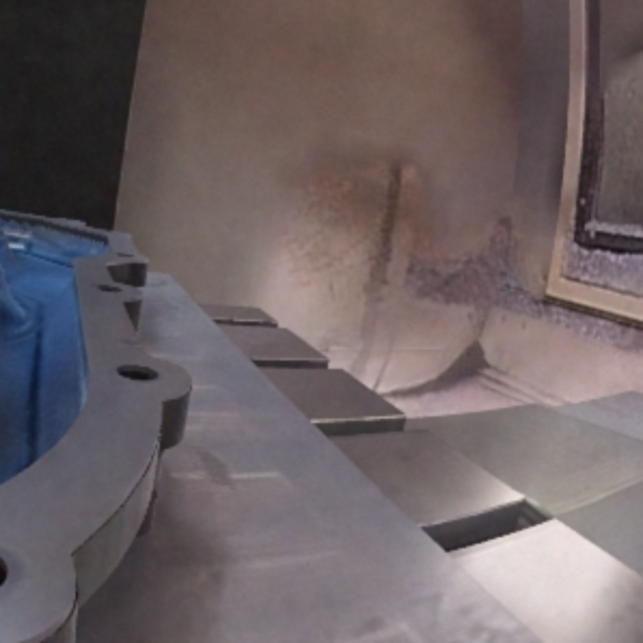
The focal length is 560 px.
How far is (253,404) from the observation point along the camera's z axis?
0.23 m

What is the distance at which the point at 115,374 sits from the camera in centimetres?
11.8

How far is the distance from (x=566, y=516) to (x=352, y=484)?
1.059ft

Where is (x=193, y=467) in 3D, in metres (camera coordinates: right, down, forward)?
(-0.038, 0.047, 0.168)

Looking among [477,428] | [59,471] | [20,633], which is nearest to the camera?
[20,633]

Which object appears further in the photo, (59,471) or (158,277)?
(158,277)

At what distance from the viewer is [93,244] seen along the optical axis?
0.34m

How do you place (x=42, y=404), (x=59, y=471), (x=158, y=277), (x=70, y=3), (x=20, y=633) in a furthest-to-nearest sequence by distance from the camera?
(x=70, y=3) > (x=158, y=277) > (x=42, y=404) > (x=59, y=471) > (x=20, y=633)

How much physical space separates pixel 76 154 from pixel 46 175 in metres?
0.06

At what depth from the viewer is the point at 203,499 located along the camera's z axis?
152mm

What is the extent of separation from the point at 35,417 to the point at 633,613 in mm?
200

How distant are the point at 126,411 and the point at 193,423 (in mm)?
99

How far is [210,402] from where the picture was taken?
0.726 ft

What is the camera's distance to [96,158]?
0.83 metres

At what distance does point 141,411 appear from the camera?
103 mm

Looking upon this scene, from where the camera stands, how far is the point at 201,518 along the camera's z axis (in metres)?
0.14

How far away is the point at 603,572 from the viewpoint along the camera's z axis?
18.1 centimetres

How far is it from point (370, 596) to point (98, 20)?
3.033ft

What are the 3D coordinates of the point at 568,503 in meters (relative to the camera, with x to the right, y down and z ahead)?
(0.215, 0.162, 0.436)

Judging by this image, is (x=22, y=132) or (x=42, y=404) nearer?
(x=42, y=404)

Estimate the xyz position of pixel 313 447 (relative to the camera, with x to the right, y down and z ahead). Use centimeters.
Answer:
(-0.1, 4.6, 20.0)

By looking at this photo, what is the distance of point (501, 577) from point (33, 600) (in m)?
0.17

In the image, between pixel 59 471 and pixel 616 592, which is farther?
pixel 616 592
